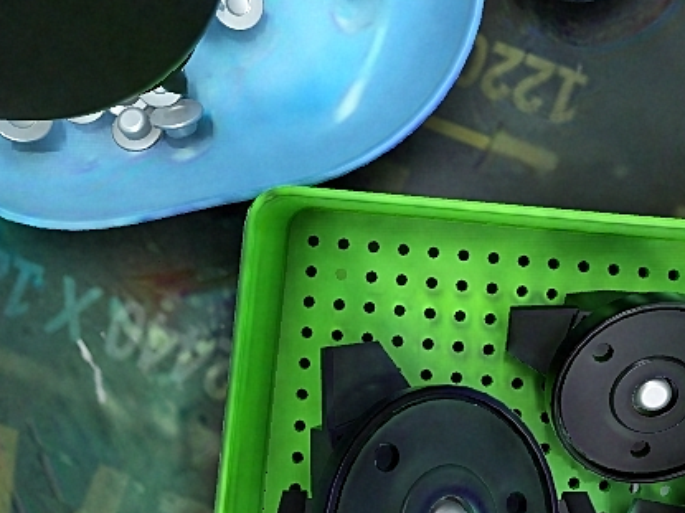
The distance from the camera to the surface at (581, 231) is 14.7 centimetres.
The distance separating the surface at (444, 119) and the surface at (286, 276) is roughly 5.8 centimetres.
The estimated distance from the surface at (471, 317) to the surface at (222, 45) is 9.4 centimetres.
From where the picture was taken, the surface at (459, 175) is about 16.3 centimetres away.
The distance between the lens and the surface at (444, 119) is 16.3 centimetres.
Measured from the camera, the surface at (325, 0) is 16.2 centimetres away.
